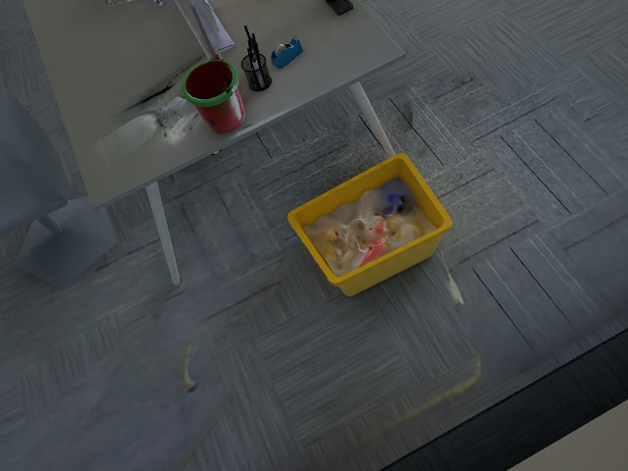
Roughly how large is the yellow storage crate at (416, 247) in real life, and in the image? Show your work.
Actual span ≈ 54.4 cm
Edge pixels: (314, 259), (433, 194)
Apparent span = √((433 − 314)² + (259 − 194)²) = 136 px
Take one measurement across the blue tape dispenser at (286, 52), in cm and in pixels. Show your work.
Actual span ≈ 12.7 cm
Edge pixels: (272, 64), (300, 41)
Apparent span = √((300 − 272)² + (64 − 41)²) = 36 px
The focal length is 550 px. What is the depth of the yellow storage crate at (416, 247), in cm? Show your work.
Distance = focal length × actual span / apparent span = 550 × 54.4 / 136 = 220.0 cm
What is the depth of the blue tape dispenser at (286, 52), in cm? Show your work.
Distance = focal length × actual span / apparent span = 550 × 12.7 / 36 = 194.0 cm
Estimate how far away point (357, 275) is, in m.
2.082
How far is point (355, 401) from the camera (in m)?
2.124
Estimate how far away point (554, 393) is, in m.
2.028
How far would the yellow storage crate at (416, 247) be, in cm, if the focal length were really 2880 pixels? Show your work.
Distance = focal length × actual span / apparent span = 2880 × 54.4 / 136 = 1152.0 cm
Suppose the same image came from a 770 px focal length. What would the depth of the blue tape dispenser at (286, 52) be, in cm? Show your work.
Distance = focal length × actual span / apparent span = 770 × 12.7 / 36 = 271.6 cm
